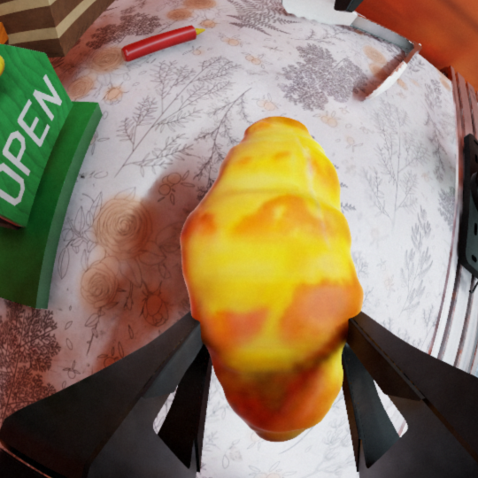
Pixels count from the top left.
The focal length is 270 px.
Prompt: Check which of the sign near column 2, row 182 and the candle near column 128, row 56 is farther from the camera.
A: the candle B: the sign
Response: A

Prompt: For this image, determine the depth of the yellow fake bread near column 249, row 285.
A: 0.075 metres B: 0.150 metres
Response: A

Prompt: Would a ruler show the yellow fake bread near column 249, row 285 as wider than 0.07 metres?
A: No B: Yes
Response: A

